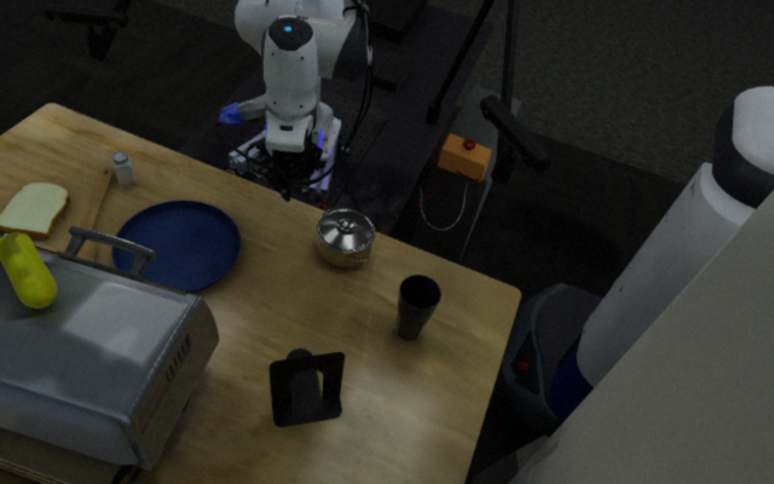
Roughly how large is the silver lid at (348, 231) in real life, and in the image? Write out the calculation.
Physical size ≈ 12.0 cm
Edge pixels: (316, 231), (374, 231)
Apparent size = 374 - 316 = 58 px
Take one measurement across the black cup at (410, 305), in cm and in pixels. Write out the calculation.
Physical size ≈ 6.8 cm
Edge pixels: (398, 299), (431, 316)
Apparent size = √((431 - 398)² + (316 - 299)²) = 37 px
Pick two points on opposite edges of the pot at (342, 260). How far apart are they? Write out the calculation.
Physical size ≈ 10.6 cm
Edge pixels: (319, 251), (369, 254)
Apparent size = √((369 - 319)² + (254 - 251)²) = 50 px
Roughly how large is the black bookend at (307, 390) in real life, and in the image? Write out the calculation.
Physical size ≈ 13.5 cm
Edge pixels: (307, 350), (307, 423)
Apparent size = 423 - 350 = 73 px
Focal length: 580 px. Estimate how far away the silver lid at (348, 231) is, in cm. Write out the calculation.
Distance from the camera = focal length × physical size / apparent size = 580 × 12.0 / 58 = 120.0 cm
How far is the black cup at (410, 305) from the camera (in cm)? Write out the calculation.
Distance from the camera = focal length × physical size / apparent size = 580 × 6.8 / 37 = 106.6 cm
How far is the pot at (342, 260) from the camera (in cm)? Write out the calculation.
Distance from the camera = focal length × physical size / apparent size = 580 × 10.6 / 50 = 123.0 cm
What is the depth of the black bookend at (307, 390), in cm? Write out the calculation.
Distance from the camera = focal length × physical size / apparent size = 580 × 13.5 / 73 = 107.3 cm
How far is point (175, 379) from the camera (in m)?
0.821
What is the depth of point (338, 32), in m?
0.969
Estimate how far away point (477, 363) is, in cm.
110.1
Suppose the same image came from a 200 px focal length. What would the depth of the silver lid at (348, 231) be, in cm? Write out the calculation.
Distance from the camera = focal length × physical size / apparent size = 200 × 12.0 / 58 = 41.4 cm
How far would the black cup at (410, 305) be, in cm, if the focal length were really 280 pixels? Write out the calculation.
Distance from the camera = focal length × physical size / apparent size = 280 × 6.8 / 37 = 51.5 cm
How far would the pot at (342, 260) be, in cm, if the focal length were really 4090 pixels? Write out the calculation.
Distance from the camera = focal length × physical size / apparent size = 4090 × 10.6 / 50 = 867.1 cm
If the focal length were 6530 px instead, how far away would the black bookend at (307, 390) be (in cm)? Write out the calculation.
Distance from the camera = focal length × physical size / apparent size = 6530 × 13.5 / 73 = 1207.6 cm
